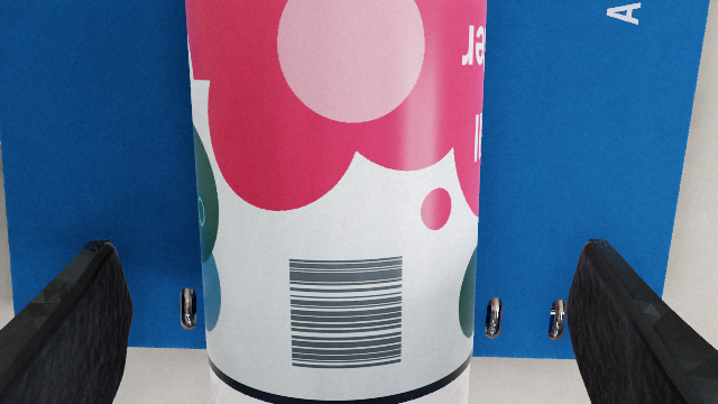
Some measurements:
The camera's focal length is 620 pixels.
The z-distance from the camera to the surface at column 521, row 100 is 16.9 centimetres.
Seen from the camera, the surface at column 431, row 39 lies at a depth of 10.8 centimetres.
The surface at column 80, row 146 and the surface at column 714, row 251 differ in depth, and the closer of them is the surface at column 80, row 146.
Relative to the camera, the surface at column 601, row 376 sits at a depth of 12.4 centimetres.
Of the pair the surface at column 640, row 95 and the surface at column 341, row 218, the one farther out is the surface at column 640, row 95.
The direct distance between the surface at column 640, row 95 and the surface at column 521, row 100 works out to 3.3 centimetres.
